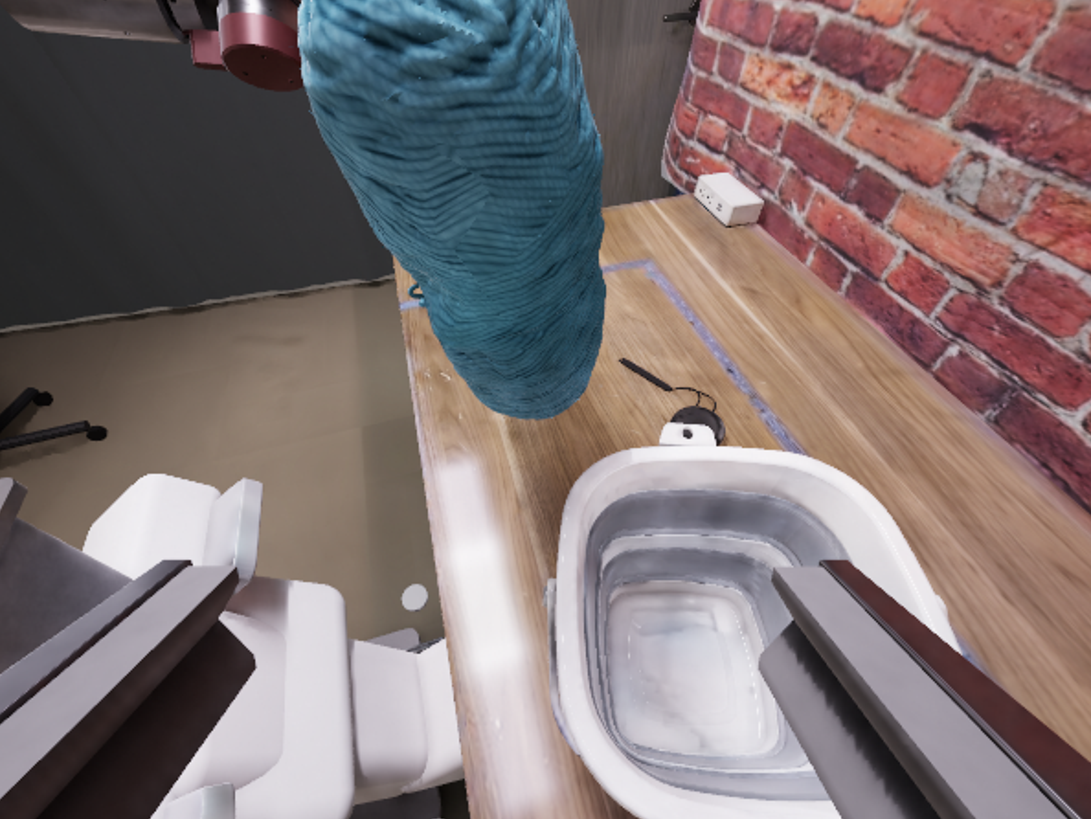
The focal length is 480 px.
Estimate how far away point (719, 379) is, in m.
0.700
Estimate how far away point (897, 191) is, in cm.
69.2
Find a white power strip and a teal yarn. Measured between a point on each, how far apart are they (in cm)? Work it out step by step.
White power strip: at (742, 206), depth ≈ 93.5 cm
Teal yarn: at (498, 129), depth ≈ 15.5 cm
Gap in the image plane ≈ 51.6 cm
Depth gap = 93.5 − 15.5 = 78.0 cm
Distance = √(gap in the image plane² + depth gap²) = √(51.6² + 78.0²) = 93.5 cm
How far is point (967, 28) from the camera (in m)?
0.575
